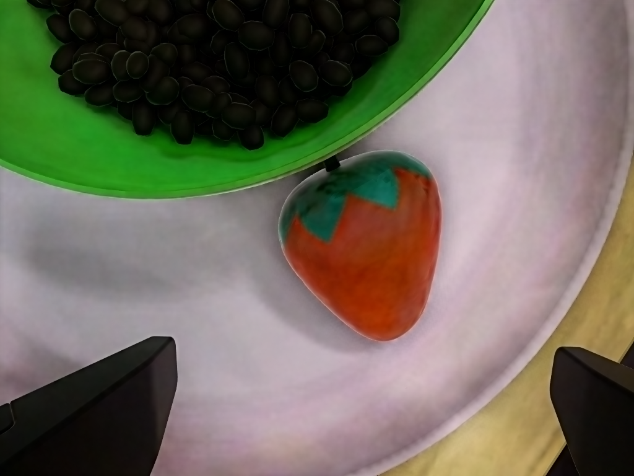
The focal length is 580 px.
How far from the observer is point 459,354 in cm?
16.9

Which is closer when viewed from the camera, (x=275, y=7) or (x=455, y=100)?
(x=275, y=7)

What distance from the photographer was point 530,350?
0.15 metres

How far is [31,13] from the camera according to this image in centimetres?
17.1

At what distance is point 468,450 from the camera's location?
179mm

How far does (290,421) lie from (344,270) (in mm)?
63

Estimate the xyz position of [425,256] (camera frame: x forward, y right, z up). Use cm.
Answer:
(14.8, 2.8, -0.5)

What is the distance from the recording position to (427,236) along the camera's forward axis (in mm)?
146

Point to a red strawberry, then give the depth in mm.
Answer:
(356, 225), 136 mm

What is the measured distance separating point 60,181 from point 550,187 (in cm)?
13.1

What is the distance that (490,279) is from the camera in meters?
0.17

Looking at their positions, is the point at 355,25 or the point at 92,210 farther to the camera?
the point at 92,210

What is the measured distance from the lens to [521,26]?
177 mm

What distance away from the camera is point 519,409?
178 mm

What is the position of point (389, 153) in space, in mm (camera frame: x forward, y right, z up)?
(150, 19, 22)

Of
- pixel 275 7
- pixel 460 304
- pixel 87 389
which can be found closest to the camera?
pixel 87 389

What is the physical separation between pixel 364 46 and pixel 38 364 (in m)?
0.14

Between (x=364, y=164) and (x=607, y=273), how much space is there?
0.09 m
